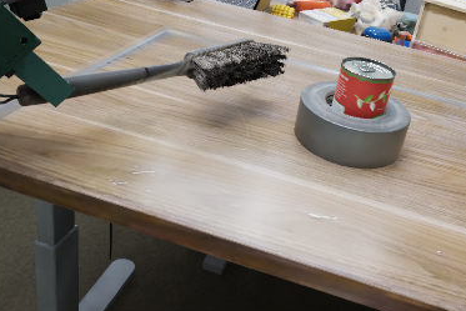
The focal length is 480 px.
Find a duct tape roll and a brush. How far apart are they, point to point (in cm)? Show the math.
Duct tape roll: at (337, 146), depth ~ 54.9 cm
Brush: at (204, 66), depth ~ 53.3 cm
Offset in the image plane ~ 17.5 cm
Depth offset = 54.9 - 53.3 = 1.6 cm
Total distance = sqrt(offset in the image plane**2 + depth offset**2) = sqrt(17.5**2 + 1.6**2) = 17.6 cm
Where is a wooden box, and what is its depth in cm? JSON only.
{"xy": [440, 16], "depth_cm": 111.1}
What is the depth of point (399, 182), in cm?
54.7
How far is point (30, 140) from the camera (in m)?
0.492
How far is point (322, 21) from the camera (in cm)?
130.1
